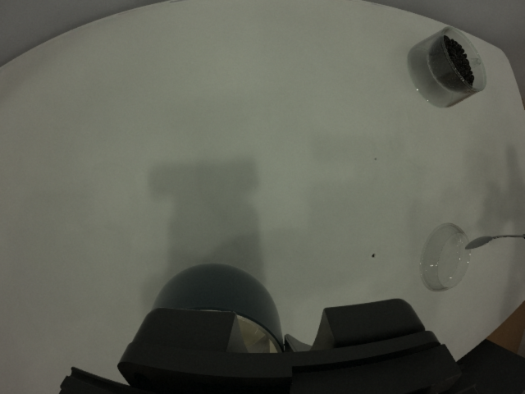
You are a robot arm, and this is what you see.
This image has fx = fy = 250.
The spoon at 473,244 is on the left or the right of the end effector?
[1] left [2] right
2
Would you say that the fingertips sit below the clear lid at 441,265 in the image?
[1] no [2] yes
2
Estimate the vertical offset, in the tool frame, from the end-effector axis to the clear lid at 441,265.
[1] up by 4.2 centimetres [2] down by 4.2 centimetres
2
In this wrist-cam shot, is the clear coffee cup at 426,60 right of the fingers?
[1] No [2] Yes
2
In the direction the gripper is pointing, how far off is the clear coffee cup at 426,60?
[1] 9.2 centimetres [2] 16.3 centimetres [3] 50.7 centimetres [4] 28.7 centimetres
2
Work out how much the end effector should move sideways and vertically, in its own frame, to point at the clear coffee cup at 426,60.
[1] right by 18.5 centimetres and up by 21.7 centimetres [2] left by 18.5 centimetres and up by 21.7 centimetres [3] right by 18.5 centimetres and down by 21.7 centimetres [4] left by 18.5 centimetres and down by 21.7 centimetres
1
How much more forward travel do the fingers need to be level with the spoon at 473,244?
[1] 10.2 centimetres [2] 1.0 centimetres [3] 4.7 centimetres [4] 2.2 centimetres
1
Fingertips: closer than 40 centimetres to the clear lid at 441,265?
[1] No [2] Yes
2
